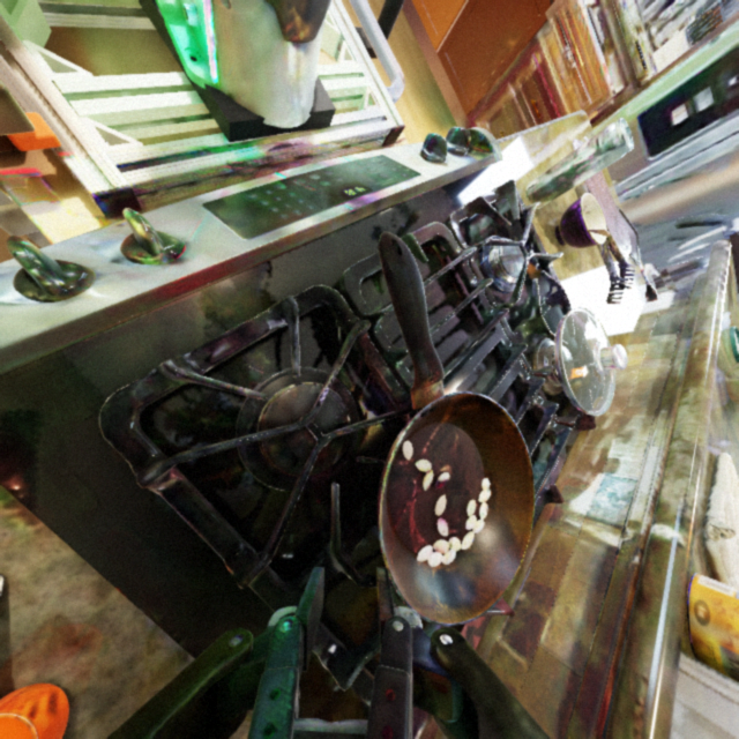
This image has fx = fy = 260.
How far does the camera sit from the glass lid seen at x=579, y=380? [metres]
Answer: 0.408
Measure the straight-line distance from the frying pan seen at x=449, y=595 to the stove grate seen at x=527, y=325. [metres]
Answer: 0.398
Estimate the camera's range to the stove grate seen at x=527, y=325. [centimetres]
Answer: 43.5
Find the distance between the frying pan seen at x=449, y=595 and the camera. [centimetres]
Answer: 23.7
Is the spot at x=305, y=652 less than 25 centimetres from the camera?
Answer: yes
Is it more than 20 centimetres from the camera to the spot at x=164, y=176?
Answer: yes
